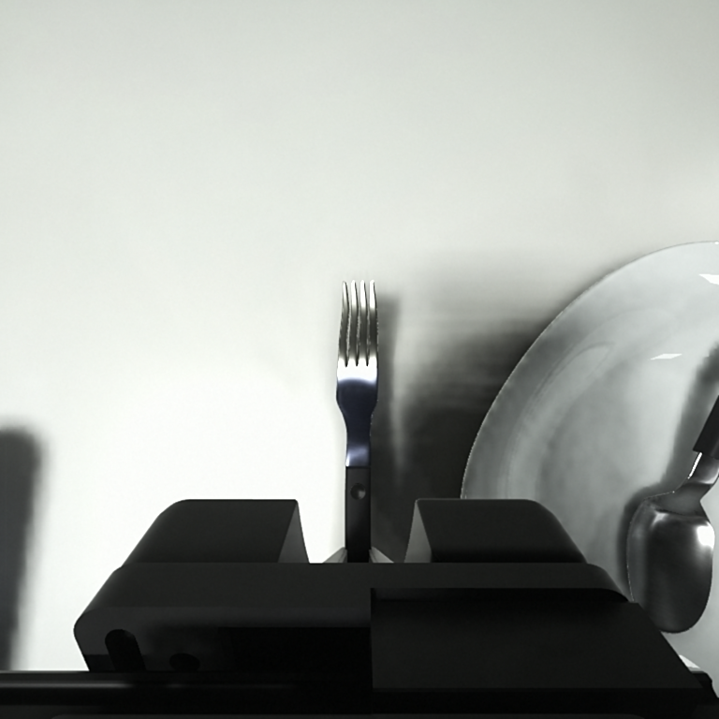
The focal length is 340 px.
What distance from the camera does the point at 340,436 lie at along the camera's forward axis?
6.79 inches

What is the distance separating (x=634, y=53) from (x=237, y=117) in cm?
24.7

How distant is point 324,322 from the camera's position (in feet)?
0.60

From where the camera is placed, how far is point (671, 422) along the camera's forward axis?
16.9cm

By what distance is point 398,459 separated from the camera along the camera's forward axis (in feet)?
0.56

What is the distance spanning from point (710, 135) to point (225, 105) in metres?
0.29

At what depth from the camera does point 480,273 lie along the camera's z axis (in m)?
0.19

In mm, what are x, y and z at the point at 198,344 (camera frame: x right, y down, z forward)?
(-87, -8, 180)

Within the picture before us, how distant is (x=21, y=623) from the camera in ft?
0.52

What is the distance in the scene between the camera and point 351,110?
202 millimetres

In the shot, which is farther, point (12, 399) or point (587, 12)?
point (587, 12)

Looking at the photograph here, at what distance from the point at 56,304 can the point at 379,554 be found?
0.21m

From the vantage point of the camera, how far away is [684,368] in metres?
0.17

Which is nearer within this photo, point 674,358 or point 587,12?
point 674,358

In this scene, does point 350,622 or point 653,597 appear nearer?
point 350,622

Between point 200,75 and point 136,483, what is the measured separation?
0.789 ft

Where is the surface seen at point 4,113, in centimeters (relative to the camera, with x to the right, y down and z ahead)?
(-21.4, -14.8, 20.3)
